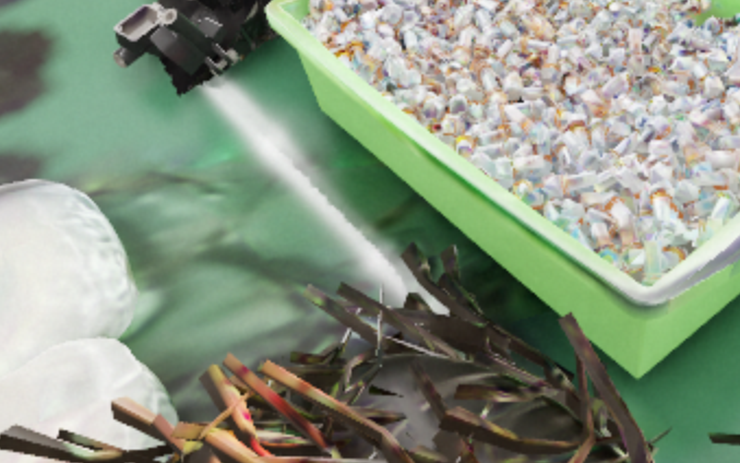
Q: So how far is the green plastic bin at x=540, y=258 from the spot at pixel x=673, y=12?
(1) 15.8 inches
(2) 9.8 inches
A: 2
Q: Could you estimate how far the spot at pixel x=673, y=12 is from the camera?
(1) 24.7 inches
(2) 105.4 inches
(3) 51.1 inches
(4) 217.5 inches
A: 1
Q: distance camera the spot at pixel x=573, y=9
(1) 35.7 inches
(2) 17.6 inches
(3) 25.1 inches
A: 3
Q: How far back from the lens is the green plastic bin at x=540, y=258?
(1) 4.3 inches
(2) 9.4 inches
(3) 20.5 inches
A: 3
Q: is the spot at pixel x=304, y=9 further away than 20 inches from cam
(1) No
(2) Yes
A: 2
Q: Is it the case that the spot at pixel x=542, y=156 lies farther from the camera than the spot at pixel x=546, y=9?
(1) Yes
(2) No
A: 2
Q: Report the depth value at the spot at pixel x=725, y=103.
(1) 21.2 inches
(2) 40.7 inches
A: 1
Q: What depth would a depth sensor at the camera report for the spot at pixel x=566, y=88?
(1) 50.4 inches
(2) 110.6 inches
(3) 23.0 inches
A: 3
